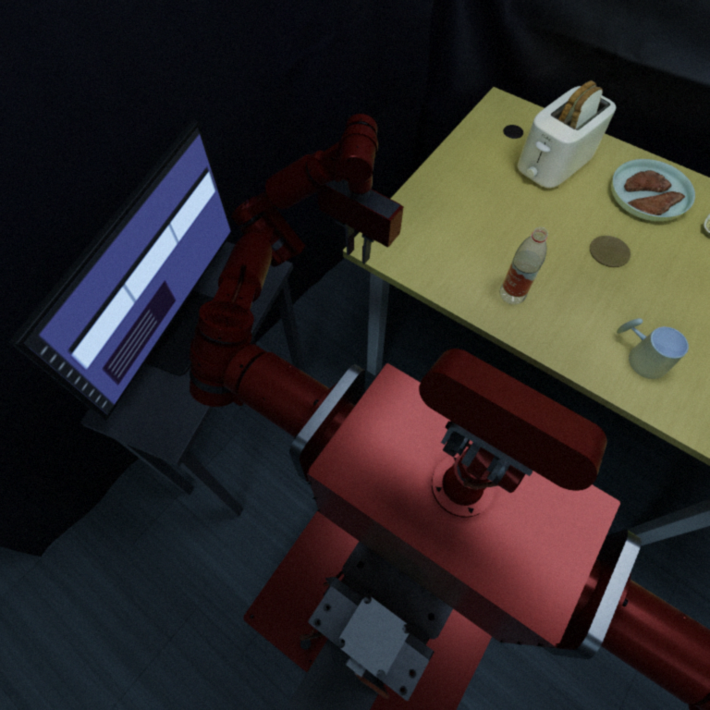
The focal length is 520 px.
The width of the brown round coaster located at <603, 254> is 0.3 feet.
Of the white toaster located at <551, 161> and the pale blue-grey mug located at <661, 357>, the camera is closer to the pale blue-grey mug.
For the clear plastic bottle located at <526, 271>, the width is 0.2 feet.
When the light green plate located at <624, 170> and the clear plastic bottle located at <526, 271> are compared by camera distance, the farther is the light green plate.
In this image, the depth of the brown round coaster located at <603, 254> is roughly 4.2 feet.
